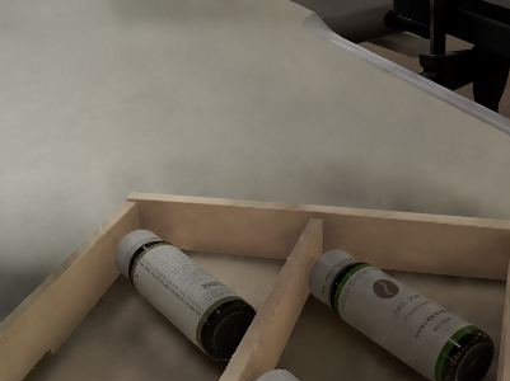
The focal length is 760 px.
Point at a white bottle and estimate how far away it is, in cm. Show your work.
Position in the image: (163, 264)
Opposite edges: (167, 319), (207, 270)
Size in pixels = √((207 − 167)² + (319 − 270)²) = 63 px
Actual size ≈ 2.4 cm
Distance = focal length × actual size ÷ size in pixels = 760 × 2.4 ÷ 63 = 29.0 cm
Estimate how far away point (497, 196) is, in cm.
38.9
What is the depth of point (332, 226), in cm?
32.9
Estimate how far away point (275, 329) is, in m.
0.272
